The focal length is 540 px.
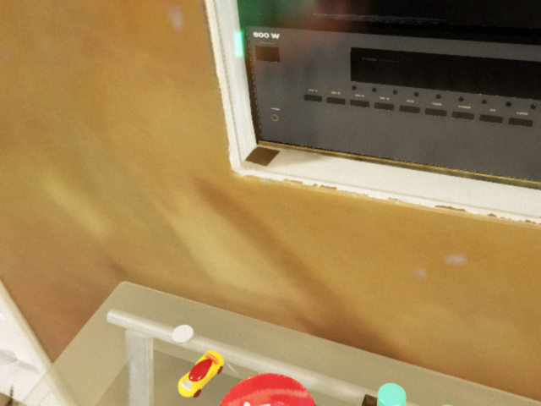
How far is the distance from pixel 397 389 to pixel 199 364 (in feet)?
1.009

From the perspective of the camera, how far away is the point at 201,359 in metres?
0.741

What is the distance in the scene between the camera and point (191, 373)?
0.721 metres

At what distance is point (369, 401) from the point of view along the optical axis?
578mm

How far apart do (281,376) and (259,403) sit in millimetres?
53

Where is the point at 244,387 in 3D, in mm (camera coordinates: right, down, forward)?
(-32, 230, 676)

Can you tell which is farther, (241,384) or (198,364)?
(198,364)

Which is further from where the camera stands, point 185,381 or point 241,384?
point 185,381

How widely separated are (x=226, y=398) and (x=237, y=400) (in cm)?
2.1

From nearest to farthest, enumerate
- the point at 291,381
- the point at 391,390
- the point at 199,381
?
1. the point at 391,390
2. the point at 291,381
3. the point at 199,381

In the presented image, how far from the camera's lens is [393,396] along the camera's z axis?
0.507 metres

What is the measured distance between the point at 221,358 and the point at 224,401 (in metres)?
0.087

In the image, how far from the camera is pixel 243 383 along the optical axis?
673 mm

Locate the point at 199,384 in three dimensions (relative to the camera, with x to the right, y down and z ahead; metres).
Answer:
(-0.093, 0.238, 0.713)

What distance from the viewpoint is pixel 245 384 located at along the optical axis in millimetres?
675

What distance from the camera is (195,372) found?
72.0 centimetres

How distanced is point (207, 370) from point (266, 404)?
91 mm

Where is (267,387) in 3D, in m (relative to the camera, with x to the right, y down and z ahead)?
(-0.004, 0.233, 0.685)

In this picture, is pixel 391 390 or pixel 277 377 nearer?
pixel 391 390

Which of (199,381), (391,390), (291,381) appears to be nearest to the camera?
(391,390)

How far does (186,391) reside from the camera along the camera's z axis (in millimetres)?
708

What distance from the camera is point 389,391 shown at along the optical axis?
51.2cm

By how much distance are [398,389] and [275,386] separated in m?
0.214
